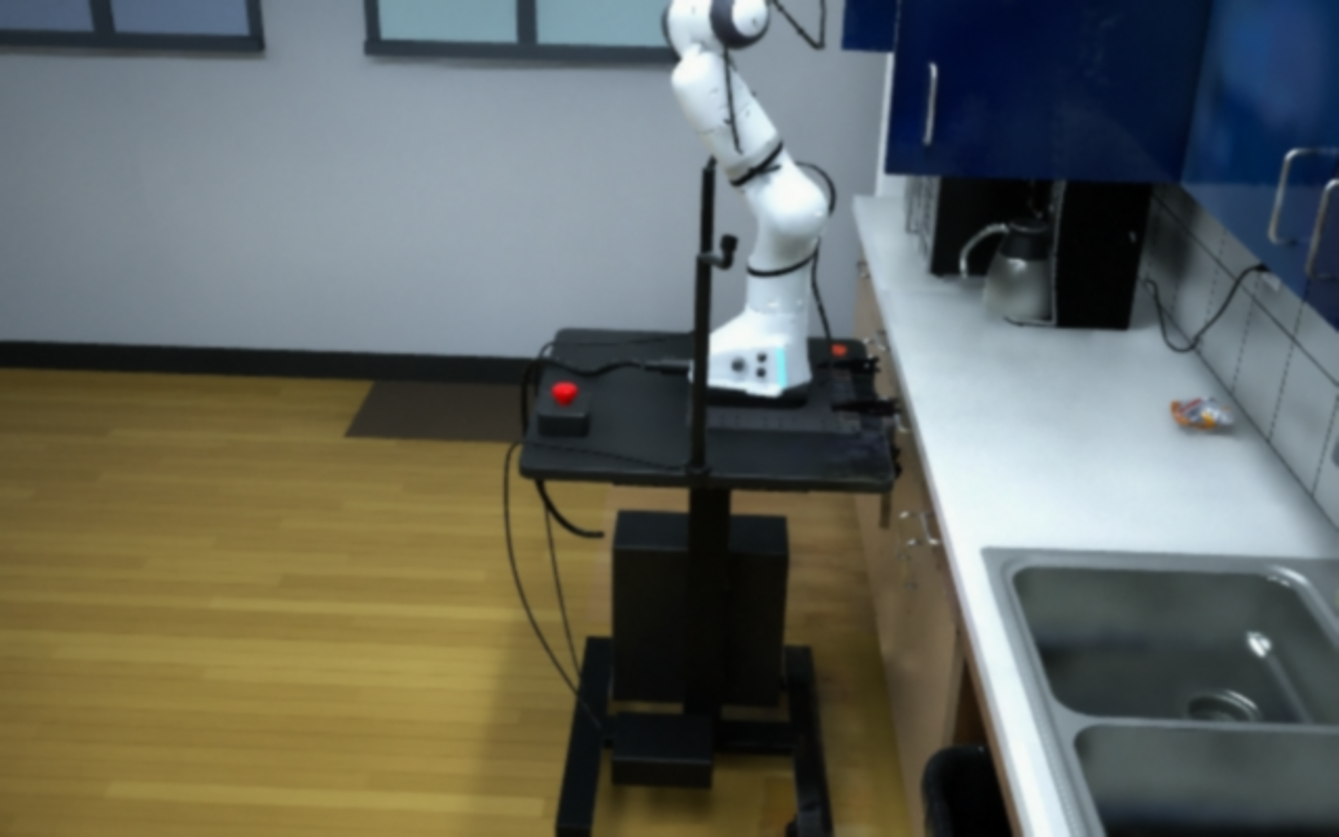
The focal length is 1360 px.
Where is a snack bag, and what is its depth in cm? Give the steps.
Position in the image: (1206, 411)
Endpoints: (1171, 413), (1232, 413)
Size in pixels = 1232 - 1171 = 61 px
Actual size: about 10.6 cm
Distance = focal length * actual size / size in pixels = 1360 * 10.6 / 61 = 236.3 cm
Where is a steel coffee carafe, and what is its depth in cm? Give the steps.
Position in the image: (1013, 281)
Endpoints: (1005, 224), (1005, 317)
Size in pixels = 317 - 224 = 93 px
Actual size: about 20.0 cm
Distance = focal length * actual size / size in pixels = 1360 * 20.0 / 93 = 292.5 cm
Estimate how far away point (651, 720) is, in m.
2.762
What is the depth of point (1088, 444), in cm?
244.0
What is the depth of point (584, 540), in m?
3.735
